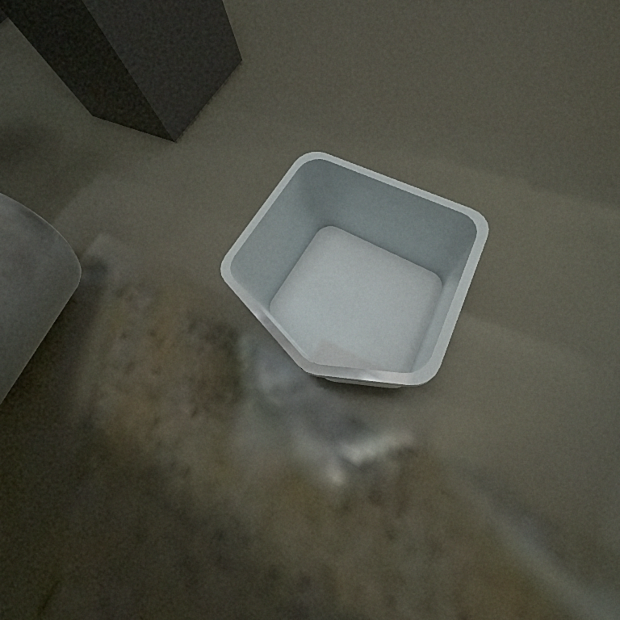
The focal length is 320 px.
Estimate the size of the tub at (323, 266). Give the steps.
Real span: about 13.5 cm
Edge pixels: (241, 234), (458, 317)
Apparent span = sqrt((458 - 241)^2 + (317 - 234)^2) = 232 px
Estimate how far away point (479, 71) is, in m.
0.321
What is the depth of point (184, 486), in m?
0.223
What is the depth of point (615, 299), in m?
0.220
